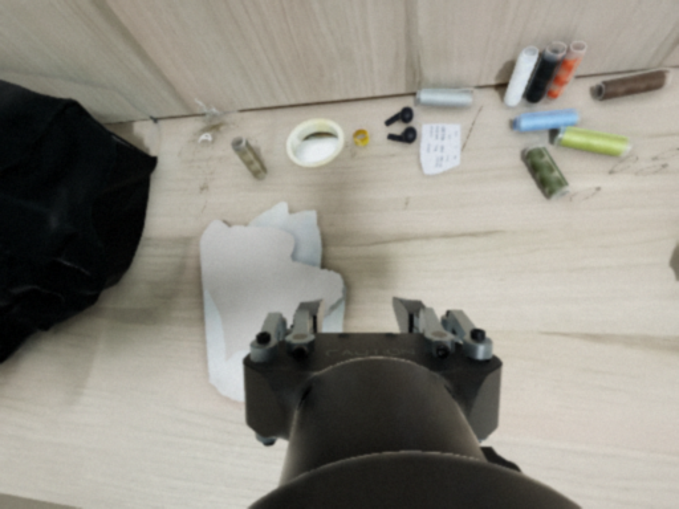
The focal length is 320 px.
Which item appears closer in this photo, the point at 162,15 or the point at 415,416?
the point at 415,416

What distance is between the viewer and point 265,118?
0.428 metres

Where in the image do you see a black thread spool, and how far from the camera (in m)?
(545, 74), 0.324 m

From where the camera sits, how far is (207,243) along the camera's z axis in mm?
368

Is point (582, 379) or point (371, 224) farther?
point (371, 224)

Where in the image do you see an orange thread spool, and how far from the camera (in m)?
(573, 52), 0.305 m

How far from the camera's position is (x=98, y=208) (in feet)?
1.097

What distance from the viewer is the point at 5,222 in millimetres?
310

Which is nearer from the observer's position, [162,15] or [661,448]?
[661,448]

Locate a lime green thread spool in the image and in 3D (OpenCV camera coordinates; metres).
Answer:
[594, 143], at (0.246, -0.107, 0.313)

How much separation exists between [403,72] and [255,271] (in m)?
0.279

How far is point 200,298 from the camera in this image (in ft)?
1.159

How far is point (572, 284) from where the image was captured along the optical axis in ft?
0.946

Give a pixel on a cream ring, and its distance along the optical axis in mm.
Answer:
(325, 125), 409 mm

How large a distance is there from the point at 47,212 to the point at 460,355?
0.401 metres

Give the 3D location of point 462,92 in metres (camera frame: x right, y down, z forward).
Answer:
(0.137, -0.181, 0.361)

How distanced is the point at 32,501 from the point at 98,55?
1109 millimetres

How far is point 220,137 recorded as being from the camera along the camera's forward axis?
0.432 m

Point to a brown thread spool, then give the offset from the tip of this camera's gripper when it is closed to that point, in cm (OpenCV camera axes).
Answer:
[612, 88], offset (26.2, -20.3, 9.5)

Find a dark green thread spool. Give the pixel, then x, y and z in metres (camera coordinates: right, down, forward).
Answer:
[551, 174], at (0.201, -0.076, 0.308)

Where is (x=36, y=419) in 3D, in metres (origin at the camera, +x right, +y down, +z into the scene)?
(-0.318, 0.173, 0.340)

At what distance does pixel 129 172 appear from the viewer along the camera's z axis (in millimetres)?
379

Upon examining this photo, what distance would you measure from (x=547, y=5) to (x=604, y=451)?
378mm
